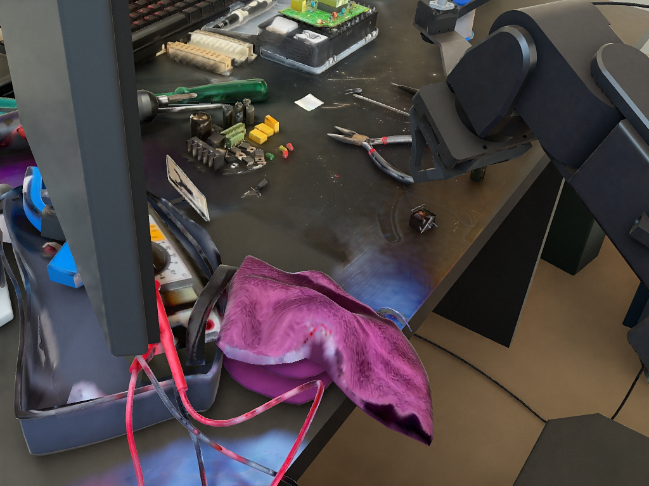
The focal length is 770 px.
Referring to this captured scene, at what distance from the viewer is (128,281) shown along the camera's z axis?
314 millimetres

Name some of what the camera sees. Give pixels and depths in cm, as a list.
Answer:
- small rectangular plate (196, 202): 71.0 cm
- purple cloth (265, 354): 52.3 cm
- small electronic component (417, 218): 71.4 cm
- dark grey finned block (193, 148): 78.3 cm
- beige terminal block (218, 61): 92.7 cm

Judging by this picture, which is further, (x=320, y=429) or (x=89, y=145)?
(x=320, y=429)

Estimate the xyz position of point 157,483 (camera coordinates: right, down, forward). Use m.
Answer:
(-0.107, 0.155, 0.497)

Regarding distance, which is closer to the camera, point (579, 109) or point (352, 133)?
point (579, 109)

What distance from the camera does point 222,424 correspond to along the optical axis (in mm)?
478

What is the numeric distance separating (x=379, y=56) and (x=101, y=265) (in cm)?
76.0

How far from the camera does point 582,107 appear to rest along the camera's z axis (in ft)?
1.575

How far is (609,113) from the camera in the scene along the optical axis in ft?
1.548

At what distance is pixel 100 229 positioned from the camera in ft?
0.970

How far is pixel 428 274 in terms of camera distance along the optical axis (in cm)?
67.6

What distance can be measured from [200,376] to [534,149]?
500mm

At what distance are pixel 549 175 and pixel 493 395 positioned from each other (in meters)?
0.461

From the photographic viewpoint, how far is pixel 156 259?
576mm

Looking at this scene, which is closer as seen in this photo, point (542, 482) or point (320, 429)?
point (320, 429)

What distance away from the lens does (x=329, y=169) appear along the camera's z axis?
79.2 centimetres

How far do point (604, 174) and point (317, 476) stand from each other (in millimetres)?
1025

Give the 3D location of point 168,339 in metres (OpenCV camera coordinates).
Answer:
(-0.103, 0.064, 0.510)
